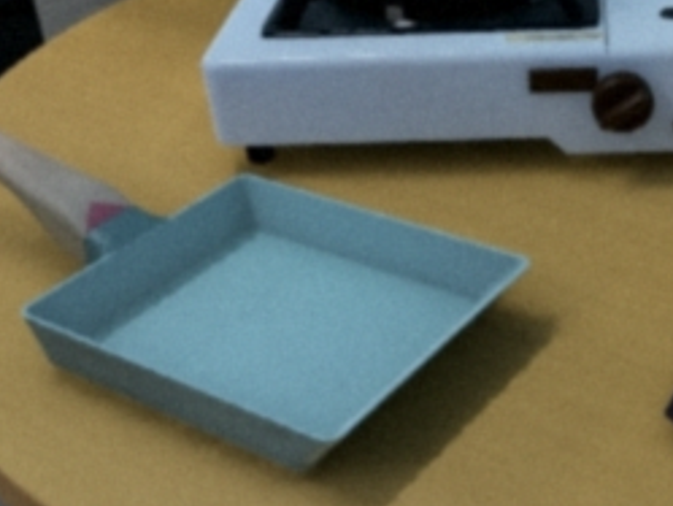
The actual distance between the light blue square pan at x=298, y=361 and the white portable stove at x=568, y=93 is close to twenty-four centimetres.
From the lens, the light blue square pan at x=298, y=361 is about sixty-three centimetres away.
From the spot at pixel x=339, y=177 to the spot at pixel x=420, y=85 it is eight centimetres.
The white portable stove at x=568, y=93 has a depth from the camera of seventy-four centimetres.
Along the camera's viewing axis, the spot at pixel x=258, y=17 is eighty-two centimetres out.
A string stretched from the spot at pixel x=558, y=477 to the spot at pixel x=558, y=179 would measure twenty-seven centimetres.
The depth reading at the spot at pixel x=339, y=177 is seventy-nine centimetres.
